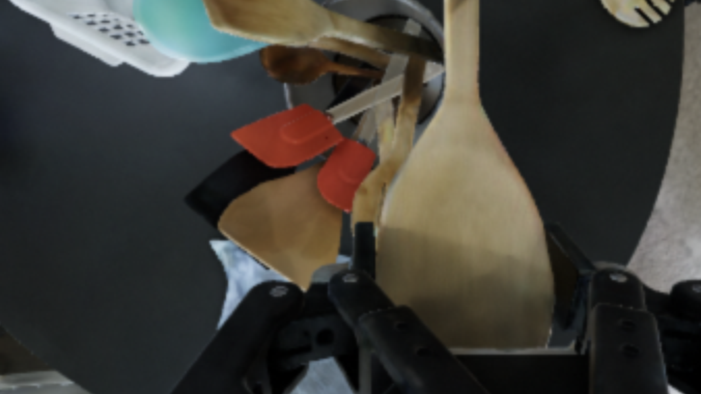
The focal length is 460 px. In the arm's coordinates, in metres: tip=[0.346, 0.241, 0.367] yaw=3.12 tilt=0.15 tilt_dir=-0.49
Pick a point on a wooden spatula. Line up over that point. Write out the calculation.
Wooden spatula: pixel (285, 208)
Where the gripper would land: (445, 108)
Gap right in the picture ~ -0.121 m
Gap up in the picture ~ -0.048 m
Picture right, in the arm's axes = (cos(yaw), sin(yaw)) = (cos(3.12), sin(3.12)) = (-1.000, 0.022)
Picture up, in the arm's axes = (-sin(yaw), cos(yaw)) = (-0.022, -1.000)
Move = gap right * picture right + gap up * picture up = -0.121 * (-1.000, 0.022) + (-0.048) * (-0.022, -1.000) = (0.122, 0.045) m
Goal = tip + move = (0.346, 0.241) + (0.122, 0.045) = (0.468, 0.286) m
Distance to move = sqrt(0.122**2 + 0.045**2) = 0.130 m
Lined up before the move (within 0.02 m)? 0.130 >= 0.02, so no
